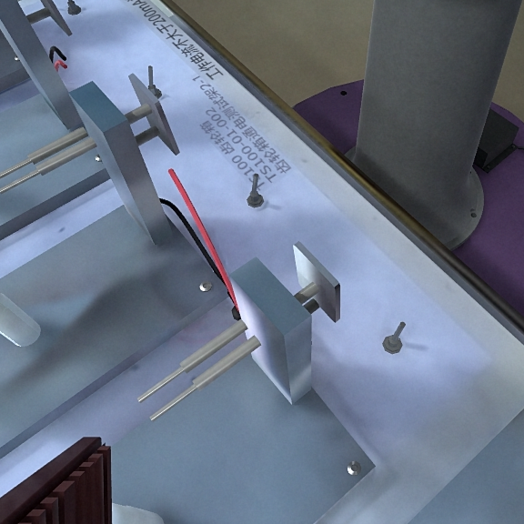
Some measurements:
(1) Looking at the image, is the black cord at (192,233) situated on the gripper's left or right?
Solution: From what I can see, left.
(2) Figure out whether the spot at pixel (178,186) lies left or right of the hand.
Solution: I'd say left.
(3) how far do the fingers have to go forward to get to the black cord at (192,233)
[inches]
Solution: That'd be 5.2in.
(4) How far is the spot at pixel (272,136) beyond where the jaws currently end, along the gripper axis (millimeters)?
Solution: Roughly 183mm ahead of the tips.
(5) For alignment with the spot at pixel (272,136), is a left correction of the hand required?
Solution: Yes
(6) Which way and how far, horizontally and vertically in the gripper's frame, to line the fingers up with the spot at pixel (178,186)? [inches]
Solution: It's 2.3in to the left and 2.9in up.
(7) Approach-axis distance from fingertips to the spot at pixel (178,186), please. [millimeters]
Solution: Roughly 96mm ahead of the tips.
